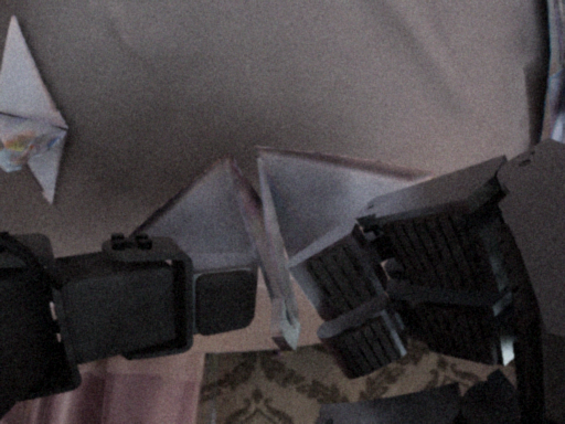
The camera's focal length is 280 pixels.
Q: The folded paper origami at (28,146) is less than 20 centimetres from camera, true? (Y/N)
A: Y
Q: How much distance separates the camera from pixel (219,288), in centimetres? Round it. Reply in plain English.
A: About 7 centimetres from the camera.
Q: how far between the folded paper origami at (28,146) and pixel (190,222)
(in centimetres) Round it. Reply in plain English.
A: Just about 10 centimetres.
Q: Calculate the distance from pixel (138,181) to pixel (219,288). (in centimetres) Round it. Reply in plain English.
A: roughly 12 centimetres
